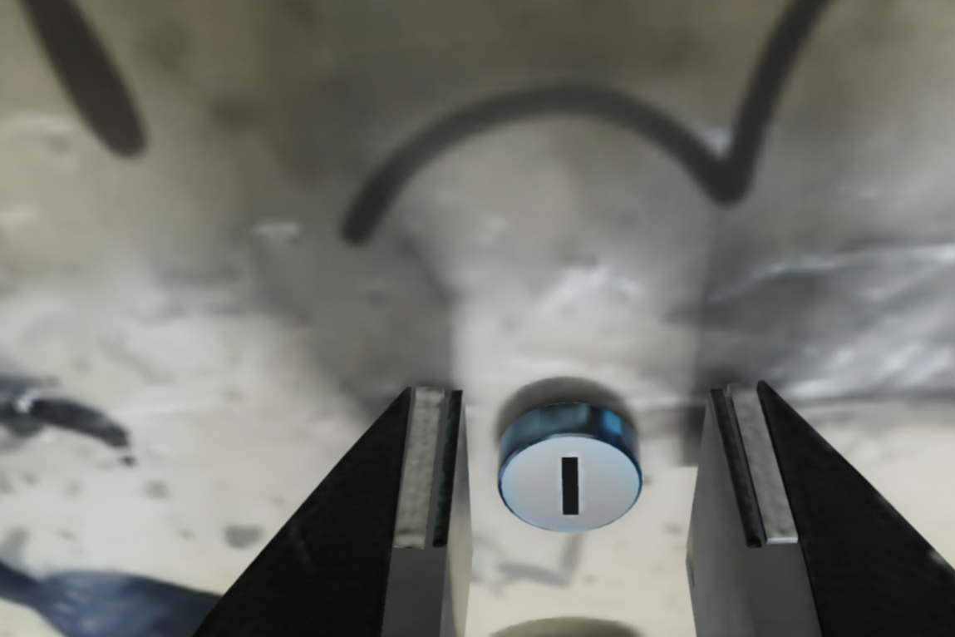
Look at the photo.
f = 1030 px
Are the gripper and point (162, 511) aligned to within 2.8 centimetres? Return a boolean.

false

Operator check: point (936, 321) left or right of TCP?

right

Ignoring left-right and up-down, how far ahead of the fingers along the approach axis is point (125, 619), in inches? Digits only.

0.4

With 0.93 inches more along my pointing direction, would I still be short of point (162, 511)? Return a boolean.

false

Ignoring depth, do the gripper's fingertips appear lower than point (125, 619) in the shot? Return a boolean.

false

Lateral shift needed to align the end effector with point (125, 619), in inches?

left 2.5

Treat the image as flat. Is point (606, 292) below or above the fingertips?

above

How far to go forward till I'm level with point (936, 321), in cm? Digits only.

1.0

